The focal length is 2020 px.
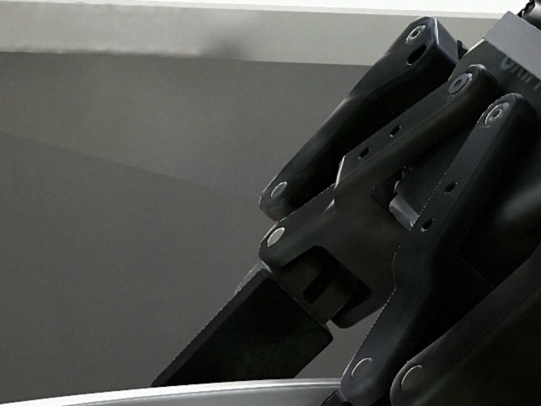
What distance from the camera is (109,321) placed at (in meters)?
2.185

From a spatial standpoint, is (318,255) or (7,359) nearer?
(318,255)

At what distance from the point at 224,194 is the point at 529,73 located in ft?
5.745

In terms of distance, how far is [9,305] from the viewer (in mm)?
2192

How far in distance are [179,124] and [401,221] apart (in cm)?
174.2

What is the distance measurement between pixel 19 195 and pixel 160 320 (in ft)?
0.665

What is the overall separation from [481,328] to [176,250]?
5.999ft

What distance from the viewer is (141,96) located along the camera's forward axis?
214.7 centimetres

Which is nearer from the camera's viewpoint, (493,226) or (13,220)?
(493,226)

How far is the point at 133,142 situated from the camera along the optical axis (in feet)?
7.071

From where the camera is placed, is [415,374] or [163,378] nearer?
[415,374]

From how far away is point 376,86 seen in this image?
456 mm

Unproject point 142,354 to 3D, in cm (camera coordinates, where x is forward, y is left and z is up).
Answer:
(218.7, 13.8, -16.3)

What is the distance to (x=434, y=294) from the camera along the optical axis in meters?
0.371

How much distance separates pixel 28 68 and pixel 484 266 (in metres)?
1.800

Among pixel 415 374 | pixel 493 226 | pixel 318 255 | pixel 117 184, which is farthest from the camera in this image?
pixel 117 184

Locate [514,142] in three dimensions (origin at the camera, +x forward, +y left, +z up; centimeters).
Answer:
(38.3, -4.6, 1.1)

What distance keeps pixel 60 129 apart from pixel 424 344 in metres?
1.802

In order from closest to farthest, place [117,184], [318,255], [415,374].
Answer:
[415,374]
[318,255]
[117,184]

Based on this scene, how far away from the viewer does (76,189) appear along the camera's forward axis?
2.167 meters

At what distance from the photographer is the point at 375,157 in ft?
1.379

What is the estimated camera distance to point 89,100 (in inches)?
84.75

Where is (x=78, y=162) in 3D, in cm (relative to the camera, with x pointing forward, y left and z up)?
(216.3, 20.5, 4.3)
